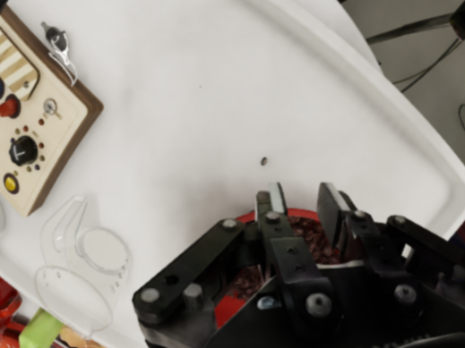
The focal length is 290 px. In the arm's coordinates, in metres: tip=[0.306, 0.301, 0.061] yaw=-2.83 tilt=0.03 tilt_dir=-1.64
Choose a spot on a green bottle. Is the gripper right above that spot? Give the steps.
Green bottle: at (38, 339)
Where the gripper would land: (280, 153)
Offset right in the image ≈ -0.286 m
Offset up in the image ≈ -0.219 m
Image right, in the arm's axes = (cos(yaw), sin(yaw)) = (cos(-2.83), sin(-2.83)) = (-0.952, -0.307)
Image up, in the arm's axes = (-sin(yaw), cos(yaw)) = (0.307, -0.952)
Move = offset right * image right + offset up * image up = -0.286 * (-0.952, -0.307) + (-0.219) * (0.307, -0.952) = (0.205, 0.296) m
Target = tip + move = (0.306, 0.301) + (0.205, 0.296) = (0.511, 0.597) m
Distance to move = sqrt(0.205^2 + 0.296^2) = 0.360 m
Lined up (within 0.02 m)? 0.360 >= 0.02, so no
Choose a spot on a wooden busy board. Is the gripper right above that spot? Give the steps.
Wooden busy board: at (8, 143)
Where the gripper would land: (280, 153)
Offset right in the image ≈ -0.256 m
Offset up in the image ≈ 0.020 m
Image right, in the arm's axes = (cos(yaw), sin(yaw)) = (cos(-2.83), sin(-2.83)) = (-0.952, -0.307)
Image up, in the arm's axes = (-sin(yaw), cos(yaw)) = (0.307, -0.952)
Move = offset right * image right + offset up * image up = -0.256 * (-0.952, -0.307) + 0.020 * (0.307, -0.952) = (0.250, 0.060) m
Target = tip + move = (0.306, 0.301) + (0.250, 0.060) = (0.556, 0.361) m
Distance to move = sqrt(0.250^2 + 0.060^2) = 0.257 m
Lined up (within 0.02 m)? 0.257 >= 0.02, so no
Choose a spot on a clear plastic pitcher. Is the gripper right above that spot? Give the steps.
Clear plastic pitcher: at (100, 264)
Where the gripper would land: (280, 153)
Offset right in the image ≈ -0.157 m
Offset up in the image ≈ -0.085 m
Image right, in the arm's axes = (cos(yaw), sin(yaw)) = (cos(-2.83), sin(-2.83)) = (-0.952, -0.307)
Image up, in the arm's axes = (-sin(yaw), cos(yaw)) = (0.307, -0.952)
Move = offset right * image right + offset up * image up = -0.157 * (-0.952, -0.307) + (-0.085) * (0.307, -0.952) = (0.123, 0.129) m
Target = tip + move = (0.306, 0.301) + (0.123, 0.129) = (0.429, 0.430) m
Distance to move = sqrt(0.123^2 + 0.129^2) = 0.178 m
Lined up (within 0.02 m)? 0.178 >= 0.02, so no
